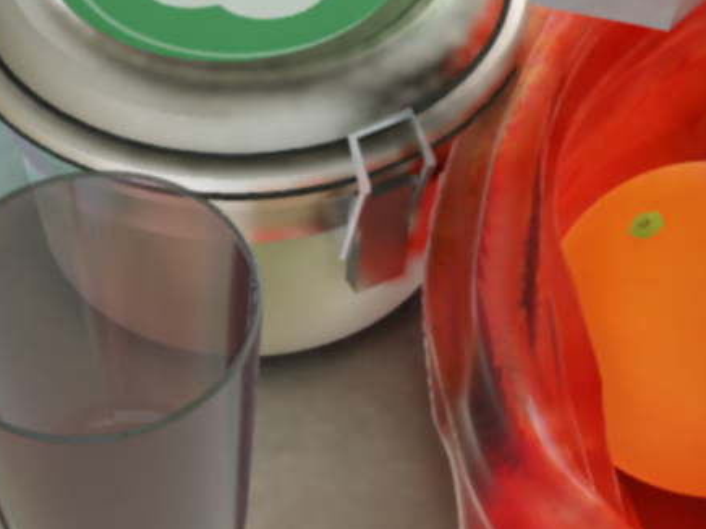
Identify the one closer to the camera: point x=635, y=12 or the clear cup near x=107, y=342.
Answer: point x=635, y=12
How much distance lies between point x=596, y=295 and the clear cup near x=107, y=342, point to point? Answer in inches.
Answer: 4.4 inches
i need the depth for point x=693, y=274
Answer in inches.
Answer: 12.0 inches
